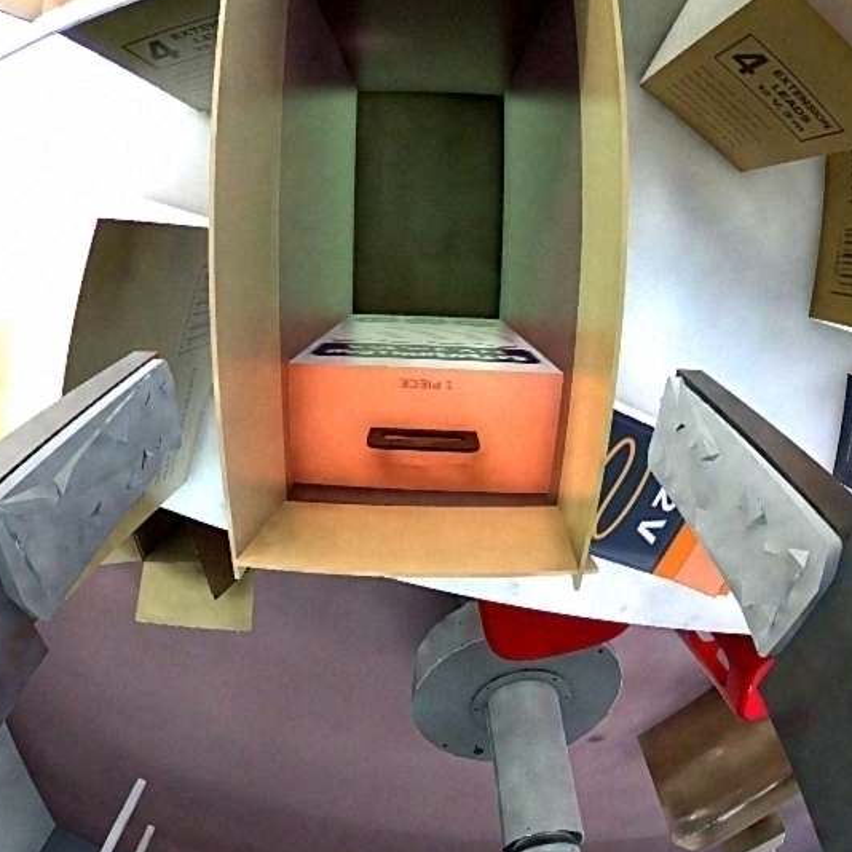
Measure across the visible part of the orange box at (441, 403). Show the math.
True size: about 10.9 cm
Opposite edges: (288, 397), (559, 408)
Size in the image = sqrt((559 - 288)^2 + (408 - 397)^2) = 271 px
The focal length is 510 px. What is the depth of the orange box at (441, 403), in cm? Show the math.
Distance = focal length * true size / size in the image = 510 * 10.9 / 271 = 20.5 cm
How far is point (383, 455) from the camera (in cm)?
20.5
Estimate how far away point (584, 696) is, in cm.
104.3
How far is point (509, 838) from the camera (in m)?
0.657
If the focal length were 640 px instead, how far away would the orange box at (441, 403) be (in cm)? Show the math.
Distance = focal length * true size / size in the image = 640 * 10.9 / 271 = 25.7 cm
